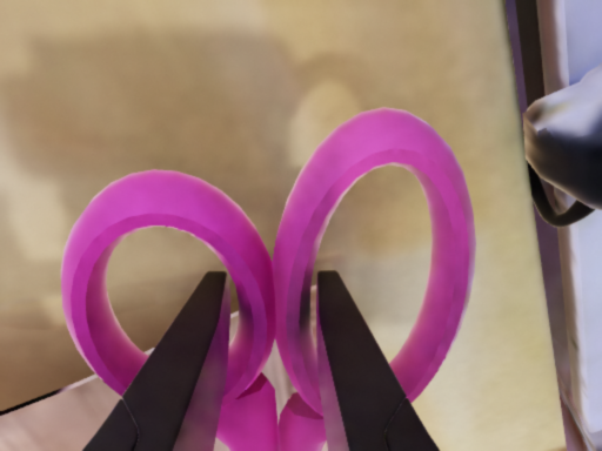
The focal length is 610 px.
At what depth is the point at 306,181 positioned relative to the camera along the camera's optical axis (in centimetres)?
10.5

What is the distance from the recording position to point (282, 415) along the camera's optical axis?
150mm

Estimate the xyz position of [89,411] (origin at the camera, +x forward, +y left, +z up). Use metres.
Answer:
(0.185, 0.064, -0.056)

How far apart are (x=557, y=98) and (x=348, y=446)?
10.2 cm

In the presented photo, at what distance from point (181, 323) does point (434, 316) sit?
53mm

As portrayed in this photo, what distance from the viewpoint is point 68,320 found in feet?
0.381

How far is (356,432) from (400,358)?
0.056m

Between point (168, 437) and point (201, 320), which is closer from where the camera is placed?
point (168, 437)

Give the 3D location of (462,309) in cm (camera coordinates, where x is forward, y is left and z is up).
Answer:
(12.4, -3.3, -1.7)

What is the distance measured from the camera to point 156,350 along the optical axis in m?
0.103

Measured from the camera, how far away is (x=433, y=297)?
12.6cm

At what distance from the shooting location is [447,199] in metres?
0.105

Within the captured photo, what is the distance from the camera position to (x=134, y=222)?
0.333ft

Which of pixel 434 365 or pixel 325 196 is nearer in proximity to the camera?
pixel 325 196

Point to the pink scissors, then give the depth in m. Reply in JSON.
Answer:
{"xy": [275, 307], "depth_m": 0.121}

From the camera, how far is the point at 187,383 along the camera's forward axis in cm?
9.7

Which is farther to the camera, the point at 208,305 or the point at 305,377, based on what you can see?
the point at 305,377
